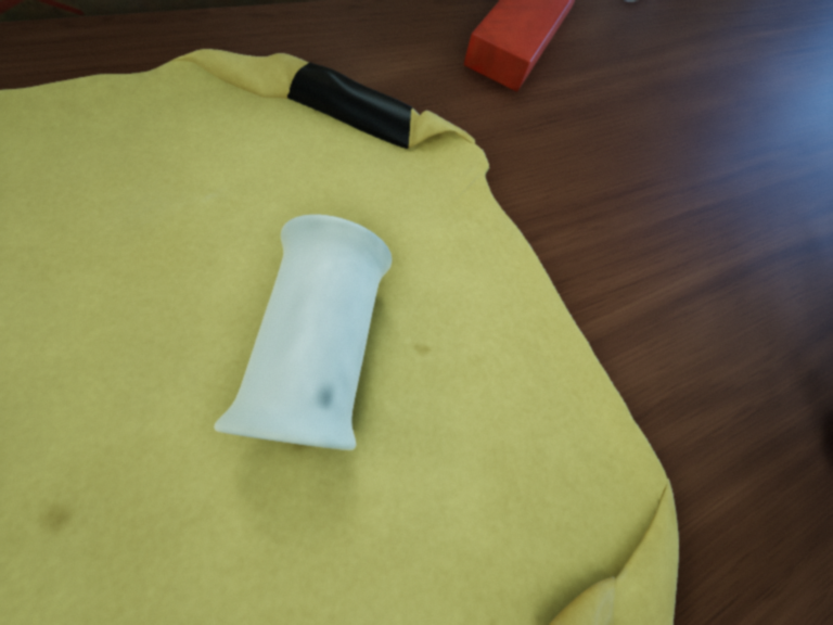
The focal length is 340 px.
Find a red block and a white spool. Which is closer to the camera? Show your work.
Red block: at (523, 28), depth ≈ 15.1 cm
White spool: at (302, 379), depth ≈ 6.7 cm
Comparison: 6.7 < 15.1
Closer to the camera: white spool
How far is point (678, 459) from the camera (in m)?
0.102
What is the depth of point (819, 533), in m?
0.100
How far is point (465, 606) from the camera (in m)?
0.079
